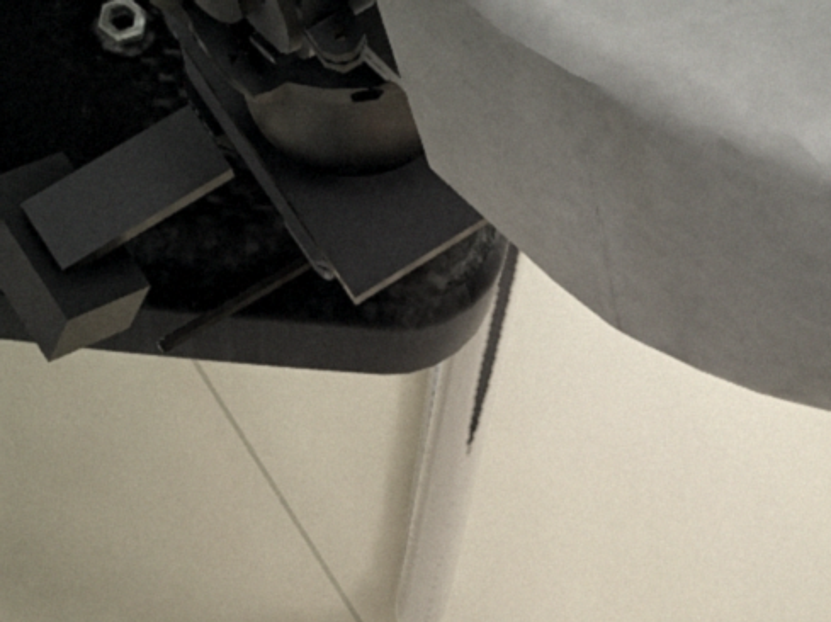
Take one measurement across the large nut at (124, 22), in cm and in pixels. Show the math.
True span ≈ 1.4 cm
Opposite edges: (98, 22), (145, 22)
Span in the image = 145 - 98 = 47 px
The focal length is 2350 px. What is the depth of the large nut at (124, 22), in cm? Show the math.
Depth = focal length * true span / span in the image = 2350 * 1.4 / 47 = 70.0 cm
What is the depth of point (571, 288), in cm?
46.4
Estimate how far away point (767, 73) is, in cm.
38.1
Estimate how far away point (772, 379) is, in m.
0.436
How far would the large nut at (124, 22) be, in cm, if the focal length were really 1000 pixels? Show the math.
Depth = focal length * true span / span in the image = 1000 * 1.4 / 47 = 29.8 cm
